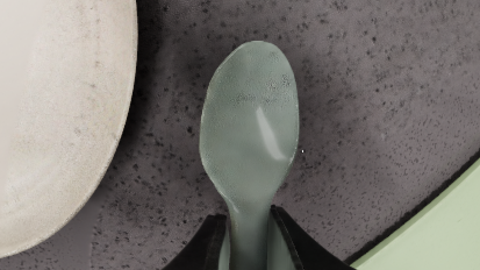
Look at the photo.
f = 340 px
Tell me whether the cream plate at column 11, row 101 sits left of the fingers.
Yes.

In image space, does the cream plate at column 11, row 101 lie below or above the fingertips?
Above.

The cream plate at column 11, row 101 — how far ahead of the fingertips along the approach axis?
About 2.8 cm.

